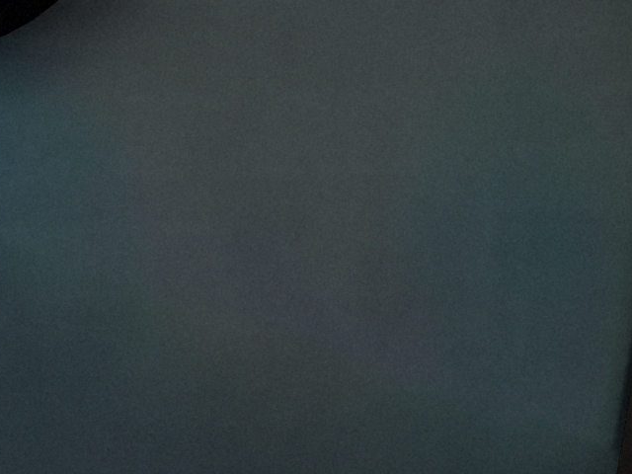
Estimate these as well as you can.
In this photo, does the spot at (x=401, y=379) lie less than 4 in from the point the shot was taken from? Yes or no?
no
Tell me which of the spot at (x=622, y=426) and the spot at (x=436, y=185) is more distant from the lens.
spot at (x=622, y=426)
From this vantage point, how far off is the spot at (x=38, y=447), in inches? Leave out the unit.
6.2
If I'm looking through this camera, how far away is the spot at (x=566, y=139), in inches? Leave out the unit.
5.1
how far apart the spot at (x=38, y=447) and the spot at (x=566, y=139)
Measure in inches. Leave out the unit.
4.4
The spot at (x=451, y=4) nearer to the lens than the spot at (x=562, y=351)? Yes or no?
yes
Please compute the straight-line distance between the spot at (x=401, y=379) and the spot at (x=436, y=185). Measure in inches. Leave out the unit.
1.5
